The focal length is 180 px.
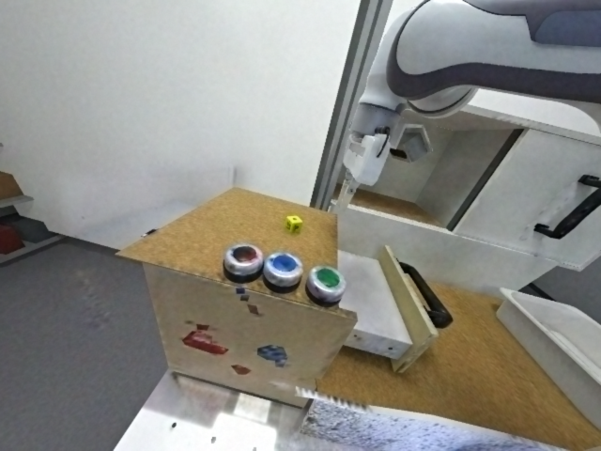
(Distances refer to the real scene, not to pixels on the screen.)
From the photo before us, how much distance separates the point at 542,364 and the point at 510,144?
680 mm

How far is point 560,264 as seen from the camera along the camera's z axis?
680 millimetres

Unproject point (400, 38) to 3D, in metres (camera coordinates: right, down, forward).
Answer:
(0.119, -0.223, 0.212)

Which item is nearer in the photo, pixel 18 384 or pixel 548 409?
pixel 548 409

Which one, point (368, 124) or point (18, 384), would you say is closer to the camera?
point (368, 124)

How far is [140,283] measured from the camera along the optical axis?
157.7cm

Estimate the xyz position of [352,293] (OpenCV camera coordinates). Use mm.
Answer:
(144, 188, 493)

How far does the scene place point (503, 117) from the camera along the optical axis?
20.25 inches

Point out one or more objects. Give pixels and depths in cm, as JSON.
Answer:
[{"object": "drawer", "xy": [395, 303], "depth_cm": 49.5}, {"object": "silver button", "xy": [280, 281], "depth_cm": 29.2}, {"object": "green button lens", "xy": [330, 275], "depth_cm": 31.5}, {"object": "green-centred button", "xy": [325, 295], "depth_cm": 28.9}, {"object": "blue button lens", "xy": [287, 263], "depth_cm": 31.6}, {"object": "white plastic tub", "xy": [547, 321], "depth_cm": 69.9}]

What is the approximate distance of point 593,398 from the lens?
0.44 m

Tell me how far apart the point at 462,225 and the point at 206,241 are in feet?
2.81

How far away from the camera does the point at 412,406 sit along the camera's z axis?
1.298 ft

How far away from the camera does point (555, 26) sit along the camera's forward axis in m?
0.15

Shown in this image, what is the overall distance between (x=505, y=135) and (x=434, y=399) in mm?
810

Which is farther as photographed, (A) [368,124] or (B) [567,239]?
(B) [567,239]

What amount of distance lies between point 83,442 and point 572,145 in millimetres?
2237

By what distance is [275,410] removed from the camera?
1.584 ft

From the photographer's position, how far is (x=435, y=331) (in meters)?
0.36
